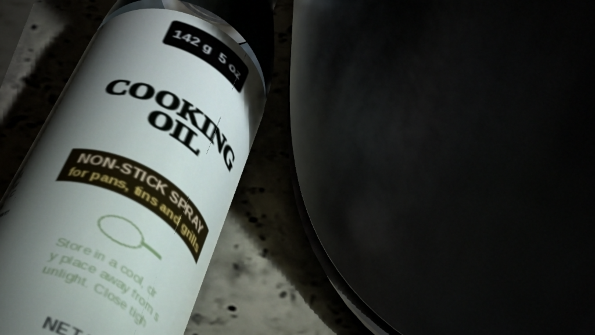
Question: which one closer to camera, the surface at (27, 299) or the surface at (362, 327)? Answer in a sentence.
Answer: Looking at the surface at (27, 299) and the surface at (362, 327), the camera sits closer to the surface at (27, 299).

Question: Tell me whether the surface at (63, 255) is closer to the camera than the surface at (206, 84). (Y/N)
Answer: Y

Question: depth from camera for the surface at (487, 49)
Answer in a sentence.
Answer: The surface at (487, 49) lies at roughly 237 millimeters from the camera.

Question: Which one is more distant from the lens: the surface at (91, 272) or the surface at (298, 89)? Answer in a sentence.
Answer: Comparing the surface at (298, 89) and the surface at (91, 272), the more distant object is the surface at (298, 89).

